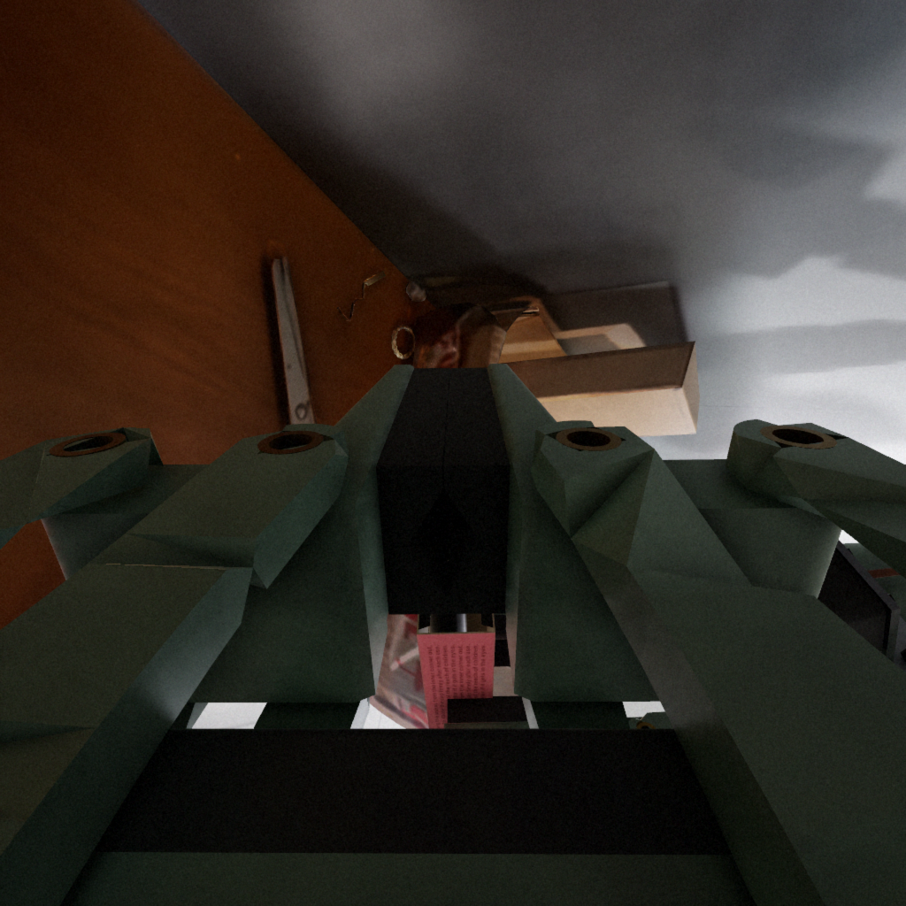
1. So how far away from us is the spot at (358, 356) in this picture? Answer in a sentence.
The camera is separated from the spot at (358, 356) by 31.4 centimetres.
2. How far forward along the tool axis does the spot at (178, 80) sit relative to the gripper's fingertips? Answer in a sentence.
Looking down the gripper's axis, the fingertips are behind the spot at (178, 80) by 15.7 centimetres.
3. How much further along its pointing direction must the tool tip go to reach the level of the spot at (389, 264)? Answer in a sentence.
In the pointing direction, the distance still to close between the jaws and the spot at (389, 264) is 25.6 centimetres.
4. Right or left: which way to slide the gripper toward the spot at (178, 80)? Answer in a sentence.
The side of the gripper that the spot at (178, 80) is on is the left.
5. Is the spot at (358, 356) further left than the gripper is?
yes
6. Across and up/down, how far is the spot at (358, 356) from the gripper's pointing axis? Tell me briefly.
Go 6.5 centimetres left and 3.0 centimetres down.
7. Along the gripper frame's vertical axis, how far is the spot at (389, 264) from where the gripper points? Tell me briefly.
It's 2.5 centimetres up in the gripper's frame.
